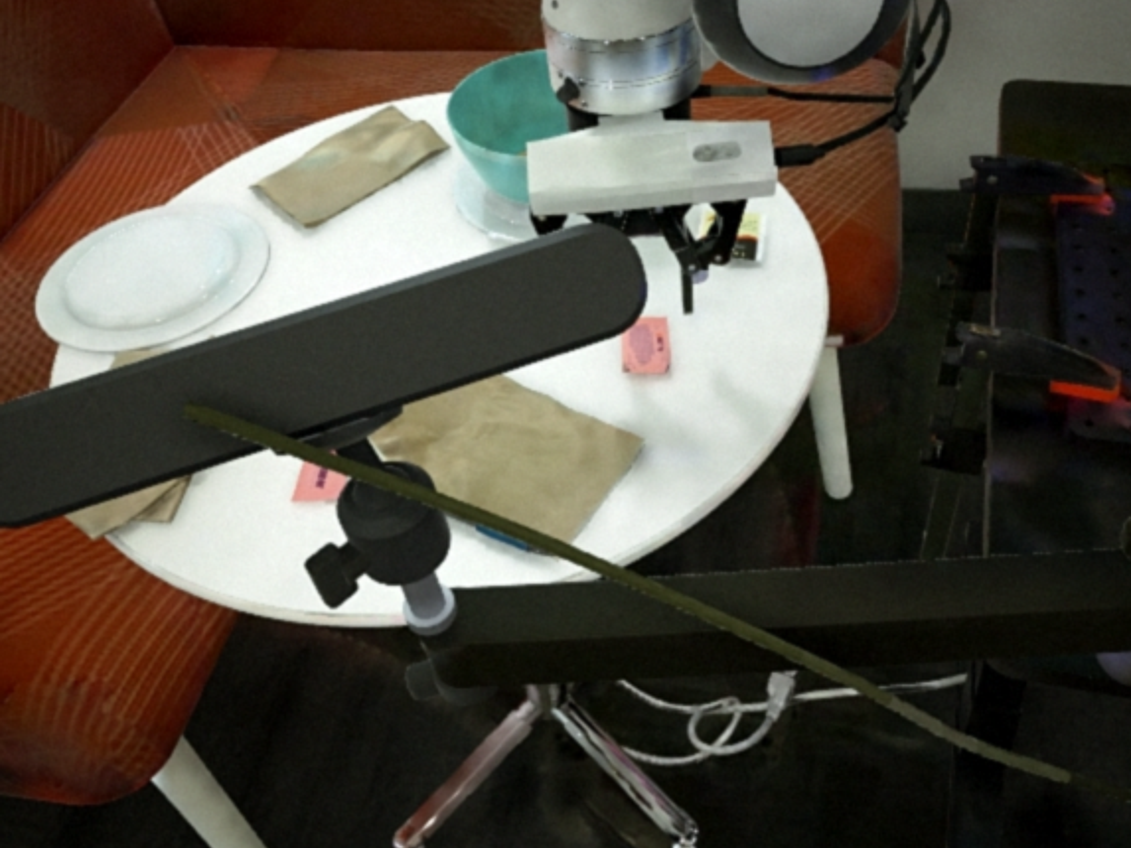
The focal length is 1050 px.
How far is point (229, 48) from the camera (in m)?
1.721
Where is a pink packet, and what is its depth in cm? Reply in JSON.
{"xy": [650, 359], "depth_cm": 75.9}
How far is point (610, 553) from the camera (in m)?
0.652
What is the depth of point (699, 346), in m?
0.773
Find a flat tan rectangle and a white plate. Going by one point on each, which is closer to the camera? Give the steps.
Flat tan rectangle: pixel (348, 152), depth ~ 96.7 cm
White plate: pixel (93, 292), depth ~ 84.7 cm
Comparison: 84.7 < 96.7
Closer to the camera: white plate
